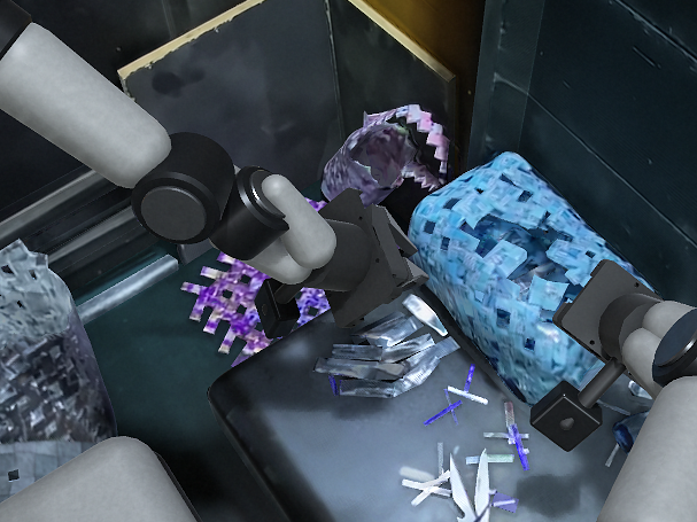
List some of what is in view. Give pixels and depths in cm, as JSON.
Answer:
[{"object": "woven container", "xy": [366, 164], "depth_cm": 128.7}, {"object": "silver strip", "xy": [388, 371], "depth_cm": 94.6}]

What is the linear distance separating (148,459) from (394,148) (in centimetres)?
48.2

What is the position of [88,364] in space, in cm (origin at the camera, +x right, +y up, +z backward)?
(-27.6, -11.0, -103.0)

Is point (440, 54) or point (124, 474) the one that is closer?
point (124, 474)

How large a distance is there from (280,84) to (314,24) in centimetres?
8.3

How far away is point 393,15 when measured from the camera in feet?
3.563

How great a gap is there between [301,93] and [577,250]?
462 mm

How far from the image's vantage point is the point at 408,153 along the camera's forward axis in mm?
1158

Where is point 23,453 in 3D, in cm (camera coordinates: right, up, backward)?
(-32.3, -19.2, -96.3)

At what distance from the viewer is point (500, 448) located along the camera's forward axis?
907 mm

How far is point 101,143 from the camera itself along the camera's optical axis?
64.8 cm

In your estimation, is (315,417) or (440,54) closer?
(315,417)

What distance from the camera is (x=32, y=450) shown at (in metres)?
0.968

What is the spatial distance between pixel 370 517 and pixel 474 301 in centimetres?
21.9

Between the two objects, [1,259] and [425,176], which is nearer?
[1,259]

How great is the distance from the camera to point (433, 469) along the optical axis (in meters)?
0.897

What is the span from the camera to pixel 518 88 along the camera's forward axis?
91.5 centimetres

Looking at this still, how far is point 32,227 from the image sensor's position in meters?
1.109
